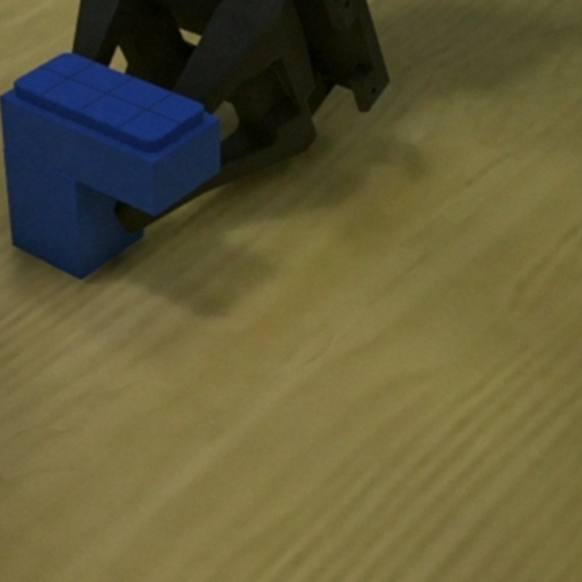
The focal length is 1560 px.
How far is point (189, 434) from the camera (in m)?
0.45
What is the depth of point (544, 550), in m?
0.40
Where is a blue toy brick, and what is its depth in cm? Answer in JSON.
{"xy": [89, 107], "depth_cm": 47.6}
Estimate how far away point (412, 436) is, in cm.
43.8
